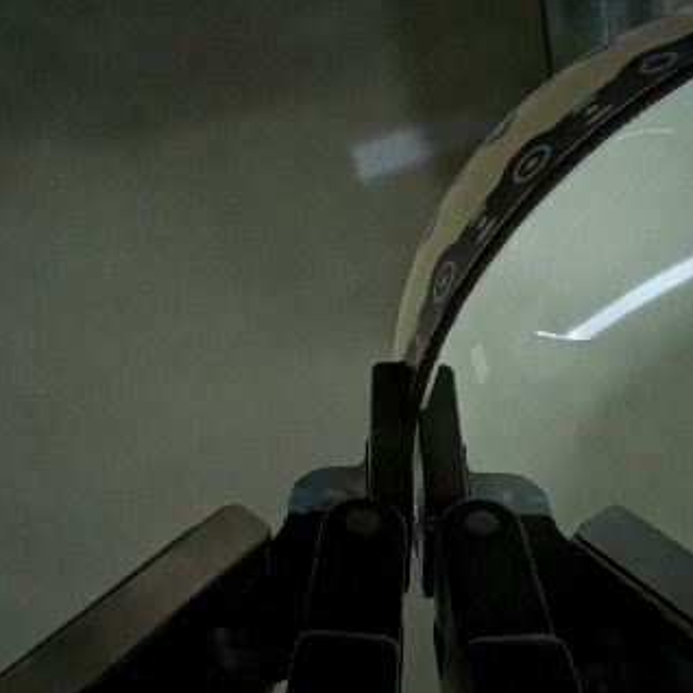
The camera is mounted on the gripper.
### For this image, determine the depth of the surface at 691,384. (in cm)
Its depth is about 23.5 cm.

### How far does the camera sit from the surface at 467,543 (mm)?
Somewhere near 112 mm.

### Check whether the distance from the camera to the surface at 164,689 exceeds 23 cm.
nope

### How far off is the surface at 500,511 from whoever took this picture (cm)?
11.7 cm or so.

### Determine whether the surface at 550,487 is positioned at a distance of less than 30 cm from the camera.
yep

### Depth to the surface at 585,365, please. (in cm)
Roughly 23.3 cm.

